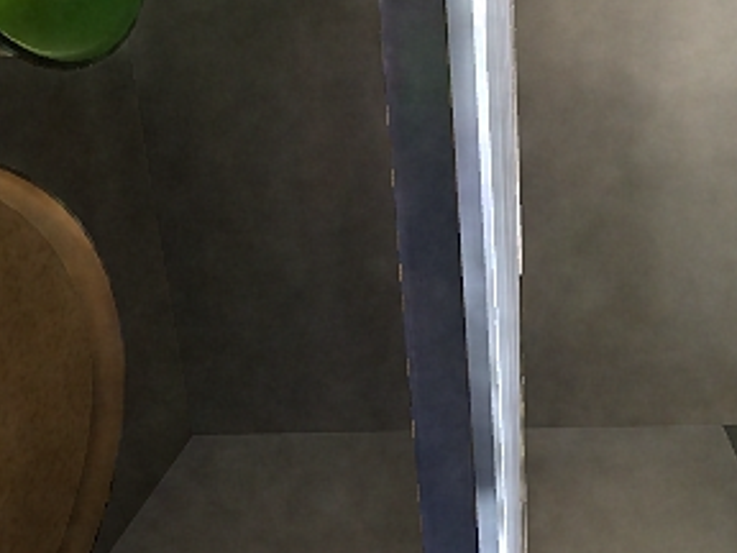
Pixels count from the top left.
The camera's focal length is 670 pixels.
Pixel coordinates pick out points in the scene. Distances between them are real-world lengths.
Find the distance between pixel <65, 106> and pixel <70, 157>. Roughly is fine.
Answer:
Approximately 0.1 m.
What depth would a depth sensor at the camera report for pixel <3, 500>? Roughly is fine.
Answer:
Approximately 0.8 m.
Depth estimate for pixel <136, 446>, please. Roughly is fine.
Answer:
Approximately 1.7 m.
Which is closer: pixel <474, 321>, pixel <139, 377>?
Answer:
Pixel <474, 321>.
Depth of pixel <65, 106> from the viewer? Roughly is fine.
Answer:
Approximately 1.3 m.
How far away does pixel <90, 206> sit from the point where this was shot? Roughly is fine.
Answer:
Approximately 1.4 m.
